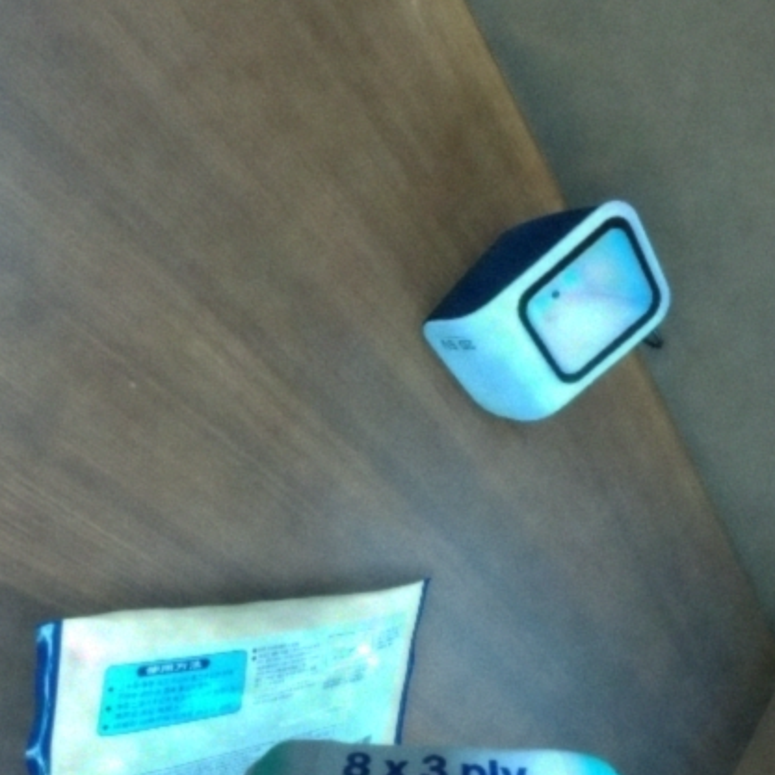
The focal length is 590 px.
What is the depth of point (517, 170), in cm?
38.6
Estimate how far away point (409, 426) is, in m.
0.375
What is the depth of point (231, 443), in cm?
30.9
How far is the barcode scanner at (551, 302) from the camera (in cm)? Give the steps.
Actual size ≈ 13.6 cm
Edges: (459, 381), (642, 227)
Size in the image = √((642 − 459)² + (381 − 227)²) = 239 px
Depth = focal length × actual size ÷ size in the image = 590 × 13.6 ÷ 239 = 33.6 cm
